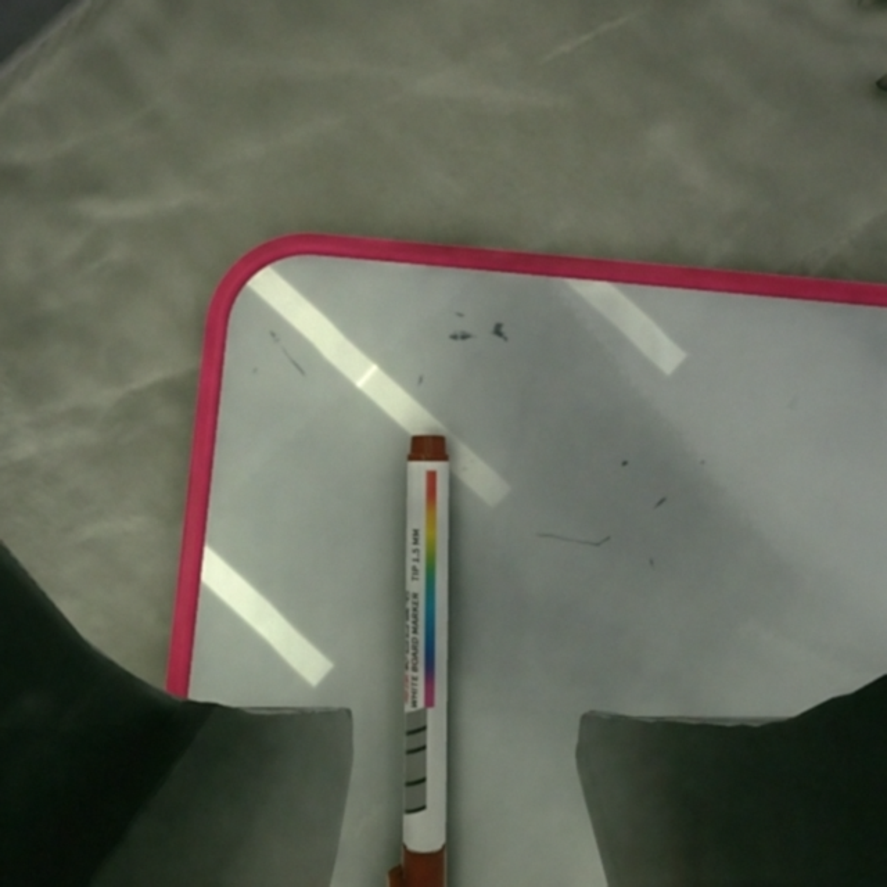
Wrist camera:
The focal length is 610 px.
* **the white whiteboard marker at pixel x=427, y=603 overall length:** 4 inches
